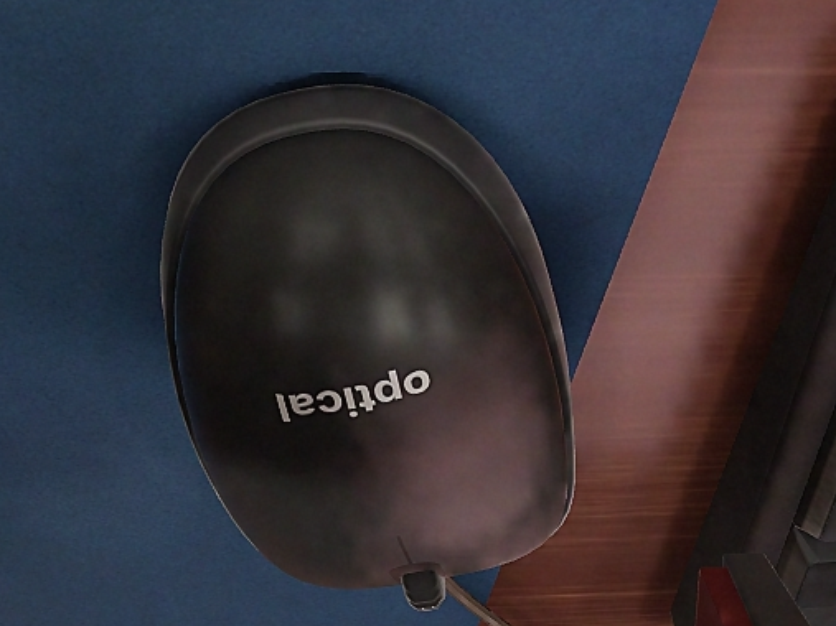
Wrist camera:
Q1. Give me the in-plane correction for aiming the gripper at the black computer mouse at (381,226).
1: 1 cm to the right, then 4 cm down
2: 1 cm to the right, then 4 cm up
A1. 2

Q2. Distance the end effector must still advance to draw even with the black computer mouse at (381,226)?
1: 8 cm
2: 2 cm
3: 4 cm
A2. 2

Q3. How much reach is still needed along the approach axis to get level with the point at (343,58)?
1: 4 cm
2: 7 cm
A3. 1

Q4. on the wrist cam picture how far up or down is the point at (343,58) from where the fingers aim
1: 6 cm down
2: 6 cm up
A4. 2

